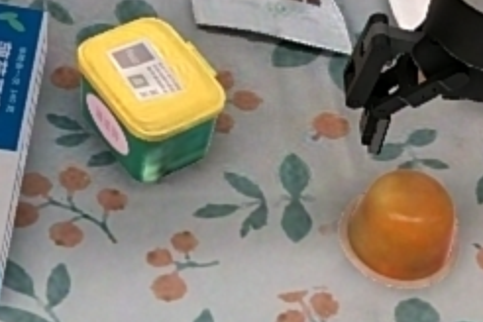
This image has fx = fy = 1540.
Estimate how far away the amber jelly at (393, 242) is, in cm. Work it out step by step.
Actual size ≈ 8.0 cm
Edges: (363, 273), (446, 190)
Apparent size = √((446 - 363)² + (273 - 190)²) = 117 px
Depth = focal length · actual size / apparent size = 1540 · 8.0 / 117 = 105.3 cm
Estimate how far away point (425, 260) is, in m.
1.049
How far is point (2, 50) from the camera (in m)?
1.030
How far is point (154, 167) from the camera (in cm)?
103.8
